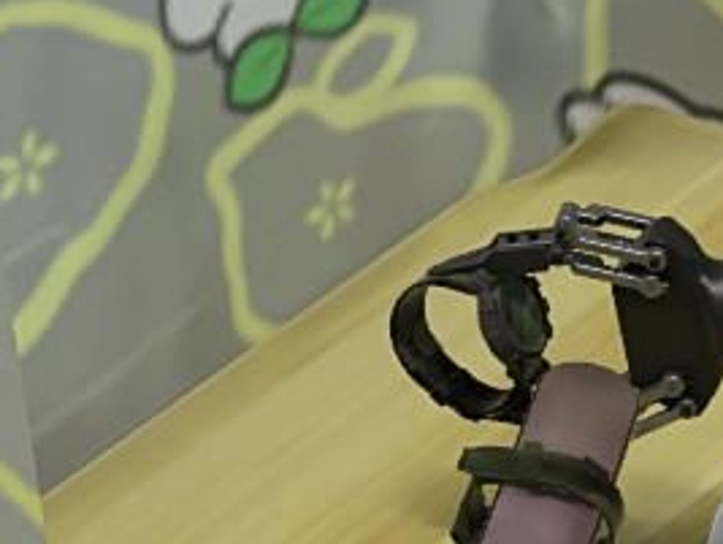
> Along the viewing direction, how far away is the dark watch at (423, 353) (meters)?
Roughly 2.55m
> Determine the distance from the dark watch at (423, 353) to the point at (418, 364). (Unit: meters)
Roughly 0.01m
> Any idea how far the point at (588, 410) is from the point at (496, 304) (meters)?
Roughly 0.08m
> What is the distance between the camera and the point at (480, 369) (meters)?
Roughly 2.71m
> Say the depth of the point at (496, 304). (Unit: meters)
Roughly 2.49m
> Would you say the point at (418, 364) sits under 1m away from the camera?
Nope
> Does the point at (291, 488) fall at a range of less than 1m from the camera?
Nope
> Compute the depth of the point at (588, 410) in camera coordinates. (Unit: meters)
Roughly 2.43m
